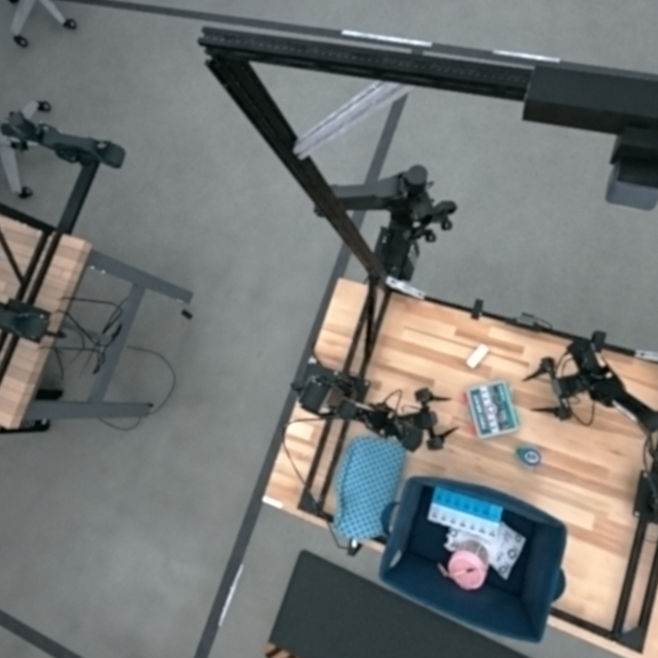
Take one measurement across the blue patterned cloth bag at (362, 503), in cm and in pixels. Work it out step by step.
Physical size: about 30.6 cm
Opposite edges: (352, 543), (379, 438)
Size in the image = sqrt((379 - 352)^2 + (543 - 438)^2) = 108 px
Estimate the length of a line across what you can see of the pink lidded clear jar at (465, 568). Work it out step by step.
Physical size: about 11.2 cm
Opposite edges: (454, 579), (486, 550)
Size in the image = sqrt((486 - 454)^2 + (579 - 550)^2) = 43 px
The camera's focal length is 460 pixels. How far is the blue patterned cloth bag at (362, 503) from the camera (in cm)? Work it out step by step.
Depth = focal length * physical size / size in the image = 460 * 30.6 / 108 = 130.3 cm
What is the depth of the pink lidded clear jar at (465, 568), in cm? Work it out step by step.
Depth = focal length * physical size / size in the image = 460 * 11.2 / 43 = 119.8 cm
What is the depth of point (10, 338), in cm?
180.8
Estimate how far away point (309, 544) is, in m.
2.243
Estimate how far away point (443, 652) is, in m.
2.028
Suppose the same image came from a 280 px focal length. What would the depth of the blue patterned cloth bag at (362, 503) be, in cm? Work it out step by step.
Depth = focal length * physical size / size in the image = 280 * 30.6 / 108 = 79.3 cm
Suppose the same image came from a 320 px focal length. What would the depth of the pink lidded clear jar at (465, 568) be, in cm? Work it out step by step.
Depth = focal length * physical size / size in the image = 320 * 11.2 / 43 = 83.3 cm
